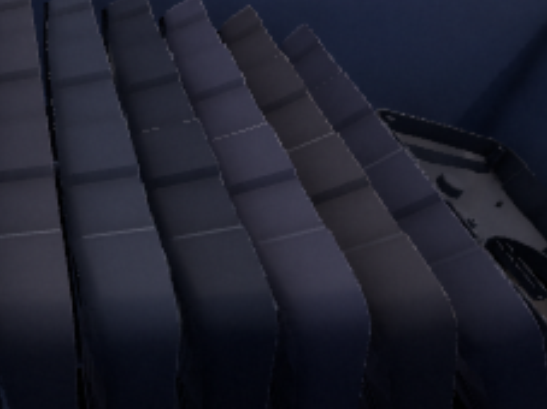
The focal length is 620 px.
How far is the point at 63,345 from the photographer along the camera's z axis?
201 millimetres

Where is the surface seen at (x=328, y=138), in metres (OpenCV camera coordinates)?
(0.025, -0.034, 0.335)

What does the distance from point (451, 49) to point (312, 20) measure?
0.15 meters

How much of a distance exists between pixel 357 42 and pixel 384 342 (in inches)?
13.61

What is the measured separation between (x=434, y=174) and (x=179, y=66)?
29.7cm

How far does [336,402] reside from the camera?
0.30 meters

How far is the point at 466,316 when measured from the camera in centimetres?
30.8

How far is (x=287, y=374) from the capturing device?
0.28 m

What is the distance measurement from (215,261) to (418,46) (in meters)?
0.41

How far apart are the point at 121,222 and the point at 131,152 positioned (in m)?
0.04

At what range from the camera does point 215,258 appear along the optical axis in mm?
242

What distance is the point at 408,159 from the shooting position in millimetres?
359

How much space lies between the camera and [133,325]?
21.4 cm

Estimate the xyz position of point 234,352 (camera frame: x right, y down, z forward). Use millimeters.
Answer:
(-17, 56, 242)

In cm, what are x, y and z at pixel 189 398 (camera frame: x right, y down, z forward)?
(-4.1, 9.0, 28.9)

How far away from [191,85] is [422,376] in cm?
18.3

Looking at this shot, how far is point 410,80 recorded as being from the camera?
2.020 feet

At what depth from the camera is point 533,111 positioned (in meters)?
0.65

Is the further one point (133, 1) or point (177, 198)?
point (133, 1)
